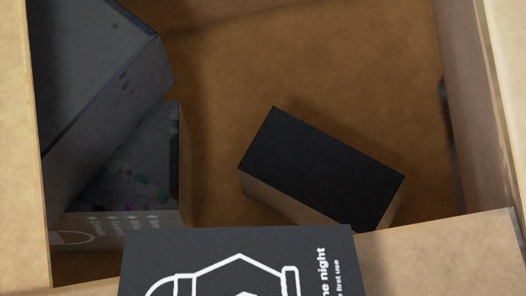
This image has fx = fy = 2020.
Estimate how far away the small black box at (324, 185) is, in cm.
130.5
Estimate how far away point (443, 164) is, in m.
1.32
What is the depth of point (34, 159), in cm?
104.8
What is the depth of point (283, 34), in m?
1.35
